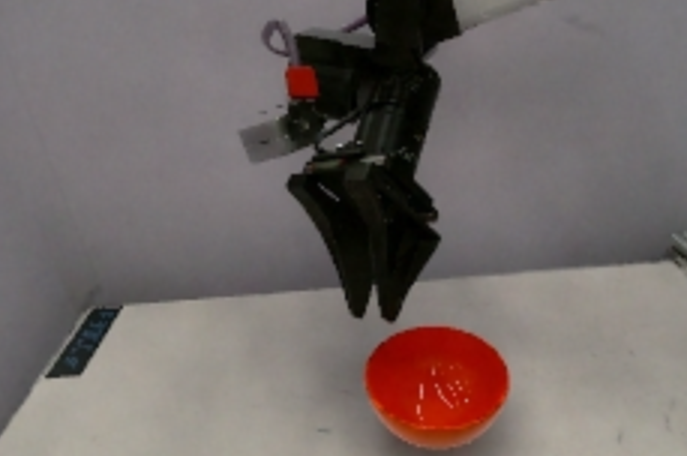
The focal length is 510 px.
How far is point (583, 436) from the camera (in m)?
0.41
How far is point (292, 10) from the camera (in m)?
0.50
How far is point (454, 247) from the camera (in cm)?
66.4
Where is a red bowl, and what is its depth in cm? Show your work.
Position in the image: (469, 379)
Edges: (366, 387), (509, 387)
Span in the image = 509 - 366 = 143 px
Real span ≈ 11.3 cm
Distance from the camera = focal length × real span / span in the image = 510 × 11.3 / 143 = 40.3 cm
